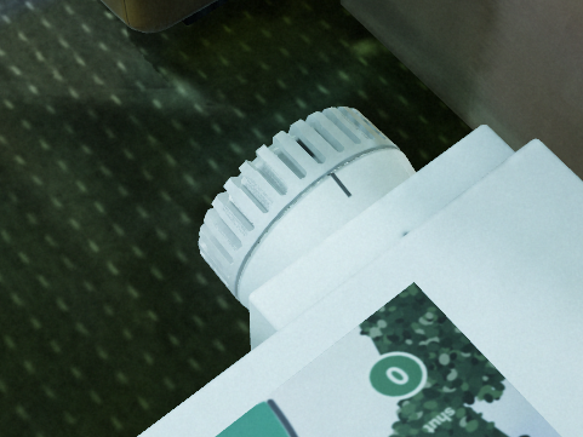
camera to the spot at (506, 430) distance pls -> 0.231m
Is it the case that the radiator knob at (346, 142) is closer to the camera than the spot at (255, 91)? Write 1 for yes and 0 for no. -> 1
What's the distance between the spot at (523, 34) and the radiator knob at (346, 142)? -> 0.505m
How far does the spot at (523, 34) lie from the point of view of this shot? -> 0.751m
